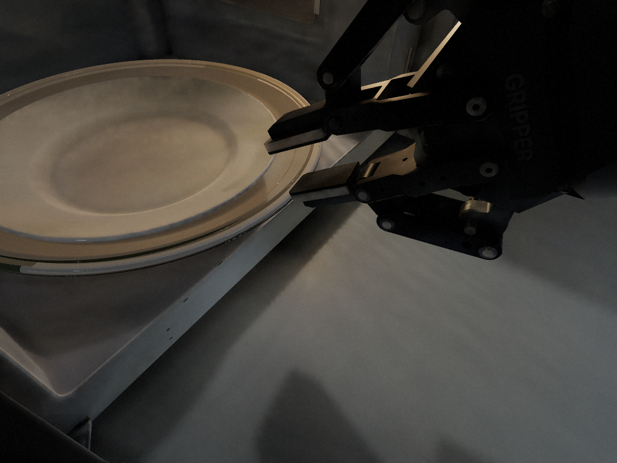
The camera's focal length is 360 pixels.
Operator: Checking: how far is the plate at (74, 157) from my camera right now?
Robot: Depth: 24.2 cm.
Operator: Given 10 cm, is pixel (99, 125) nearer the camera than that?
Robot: No
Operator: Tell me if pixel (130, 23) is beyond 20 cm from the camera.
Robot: Yes
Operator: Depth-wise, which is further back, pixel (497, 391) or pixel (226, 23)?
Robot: It's pixel (226, 23).
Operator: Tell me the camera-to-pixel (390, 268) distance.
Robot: 25.2 cm or so.
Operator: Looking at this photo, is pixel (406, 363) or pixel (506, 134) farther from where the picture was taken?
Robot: Pixel (406, 363) is the more distant one.
